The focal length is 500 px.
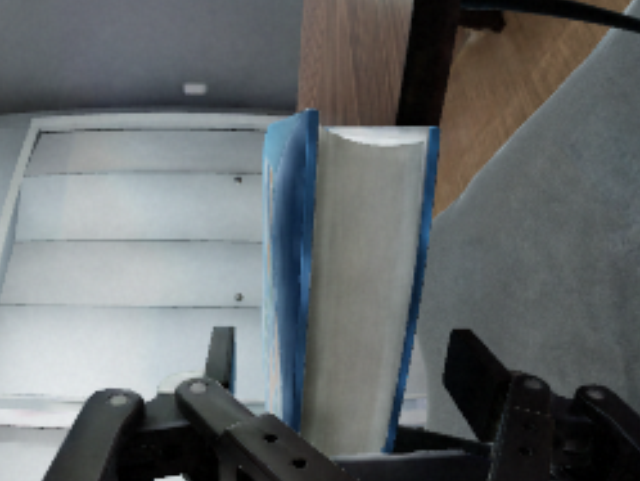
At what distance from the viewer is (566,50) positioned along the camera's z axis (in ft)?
4.628

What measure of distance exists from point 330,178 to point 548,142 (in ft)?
2.718

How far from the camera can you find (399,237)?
4.91 inches

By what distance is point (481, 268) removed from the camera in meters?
1.020

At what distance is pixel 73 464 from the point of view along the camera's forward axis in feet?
0.253

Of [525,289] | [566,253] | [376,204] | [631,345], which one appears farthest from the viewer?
[525,289]

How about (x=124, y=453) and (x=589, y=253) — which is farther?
(x=589, y=253)

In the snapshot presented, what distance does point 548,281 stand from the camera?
2.516 feet

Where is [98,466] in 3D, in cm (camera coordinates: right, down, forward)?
(-4.0, 4.1, 7.8)

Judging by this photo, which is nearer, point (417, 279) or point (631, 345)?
point (417, 279)

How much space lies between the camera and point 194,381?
111 mm

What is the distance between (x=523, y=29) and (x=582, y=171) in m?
1.191

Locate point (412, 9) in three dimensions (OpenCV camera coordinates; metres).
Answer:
(0.029, -0.072, 0.141)

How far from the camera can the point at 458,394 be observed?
15.1 cm

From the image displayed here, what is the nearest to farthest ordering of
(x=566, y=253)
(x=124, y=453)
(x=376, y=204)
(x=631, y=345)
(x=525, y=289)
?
1. (x=124, y=453)
2. (x=376, y=204)
3. (x=631, y=345)
4. (x=566, y=253)
5. (x=525, y=289)

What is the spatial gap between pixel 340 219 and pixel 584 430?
0.282 ft

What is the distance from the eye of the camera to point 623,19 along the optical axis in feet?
1.652

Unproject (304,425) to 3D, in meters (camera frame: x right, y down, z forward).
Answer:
(-0.004, 0.052, 0.133)

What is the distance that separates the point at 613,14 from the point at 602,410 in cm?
58.1

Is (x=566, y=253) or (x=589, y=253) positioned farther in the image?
(x=566, y=253)

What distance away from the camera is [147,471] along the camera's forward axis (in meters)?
0.101

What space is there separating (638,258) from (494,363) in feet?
1.906

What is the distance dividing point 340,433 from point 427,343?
3.753 ft
